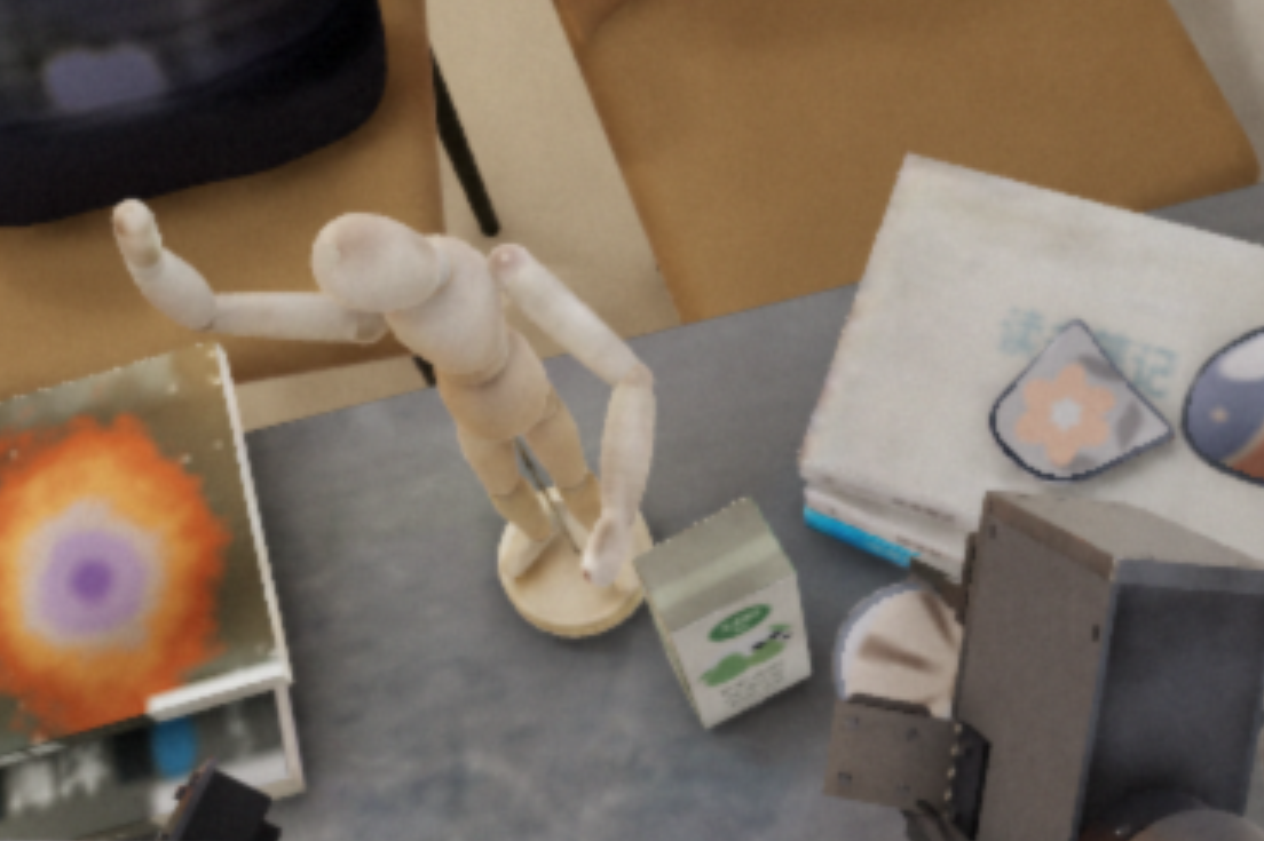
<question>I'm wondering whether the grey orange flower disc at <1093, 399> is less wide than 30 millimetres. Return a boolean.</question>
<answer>False</answer>
